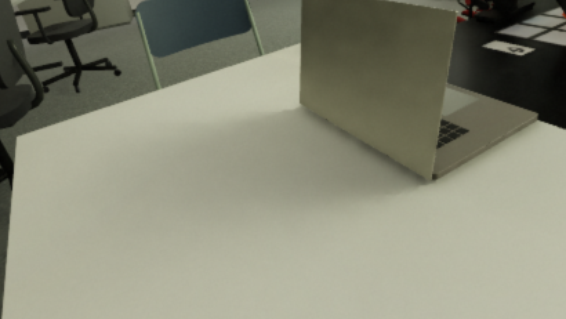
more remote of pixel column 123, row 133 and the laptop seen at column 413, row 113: Pixel column 123, row 133.
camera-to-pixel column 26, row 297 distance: 54 cm.
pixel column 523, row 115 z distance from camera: 65 cm.
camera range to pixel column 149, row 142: 83 cm.
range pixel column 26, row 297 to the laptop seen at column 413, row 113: 54 cm.
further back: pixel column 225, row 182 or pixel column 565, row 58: Pixel column 565, row 58.
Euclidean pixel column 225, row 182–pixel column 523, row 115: 50 cm.
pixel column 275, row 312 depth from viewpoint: 45 cm.
